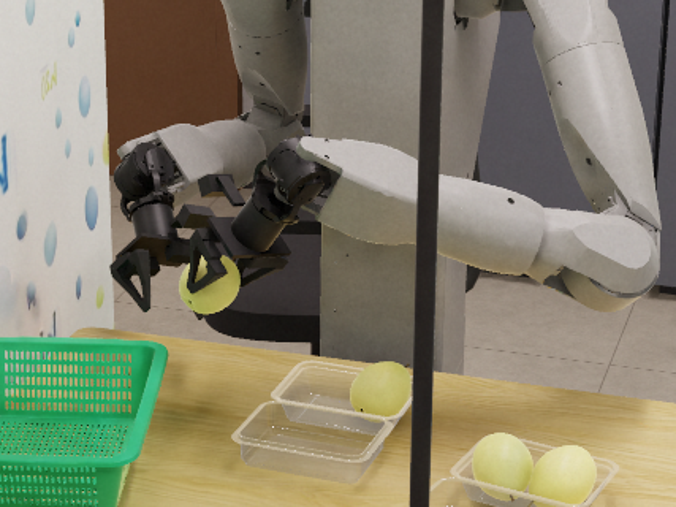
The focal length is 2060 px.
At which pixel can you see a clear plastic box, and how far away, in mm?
(298, 446), 2671 mm

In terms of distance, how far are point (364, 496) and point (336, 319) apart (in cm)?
49.9

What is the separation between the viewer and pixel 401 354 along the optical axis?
2.996m

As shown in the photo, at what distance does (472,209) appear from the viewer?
2.568 meters

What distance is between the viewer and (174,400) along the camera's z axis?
2.798m

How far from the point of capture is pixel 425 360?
2.116m

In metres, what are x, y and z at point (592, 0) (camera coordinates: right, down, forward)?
(0.337, -0.334, 2.728)

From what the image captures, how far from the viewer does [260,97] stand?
318.3cm

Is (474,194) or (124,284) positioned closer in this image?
(474,194)

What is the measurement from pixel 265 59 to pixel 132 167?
1.095 ft

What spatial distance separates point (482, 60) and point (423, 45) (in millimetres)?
1028

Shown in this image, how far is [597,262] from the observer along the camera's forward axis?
2.604m

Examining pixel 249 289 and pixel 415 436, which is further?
pixel 249 289

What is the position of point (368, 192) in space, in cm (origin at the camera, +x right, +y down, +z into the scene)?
(3.7, -7.5, 252.6)

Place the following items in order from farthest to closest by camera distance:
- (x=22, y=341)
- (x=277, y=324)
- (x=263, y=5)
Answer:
(x=277, y=324)
(x=263, y=5)
(x=22, y=341)

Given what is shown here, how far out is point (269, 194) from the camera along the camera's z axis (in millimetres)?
2594

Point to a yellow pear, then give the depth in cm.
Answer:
(496, 452), 251.3 cm

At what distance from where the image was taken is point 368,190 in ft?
8.284

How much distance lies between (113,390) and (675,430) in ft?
2.440
